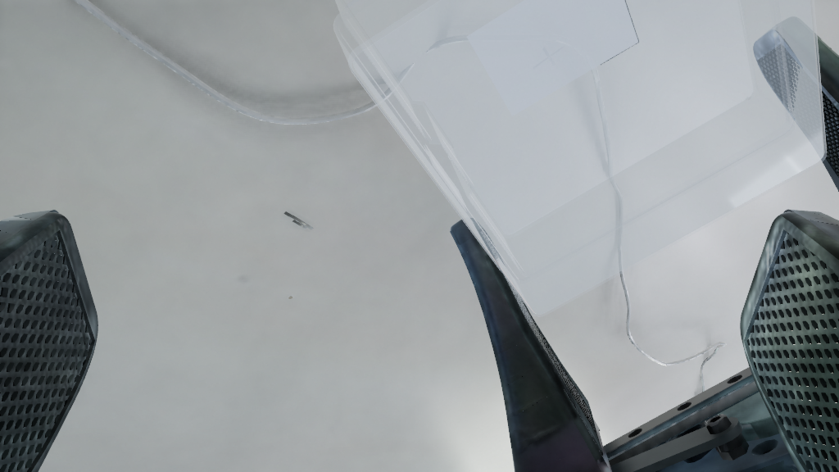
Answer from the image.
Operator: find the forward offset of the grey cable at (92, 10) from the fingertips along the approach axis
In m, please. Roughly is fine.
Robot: 0.09 m
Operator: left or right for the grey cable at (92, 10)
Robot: left
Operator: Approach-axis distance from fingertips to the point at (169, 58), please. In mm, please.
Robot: 105 mm
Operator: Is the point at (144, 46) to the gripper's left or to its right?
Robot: left
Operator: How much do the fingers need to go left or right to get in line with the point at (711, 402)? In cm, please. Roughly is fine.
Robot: right by 8 cm
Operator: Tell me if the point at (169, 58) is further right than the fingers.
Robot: nope
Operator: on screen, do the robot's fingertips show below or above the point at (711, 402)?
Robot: above
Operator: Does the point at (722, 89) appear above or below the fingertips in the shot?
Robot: above
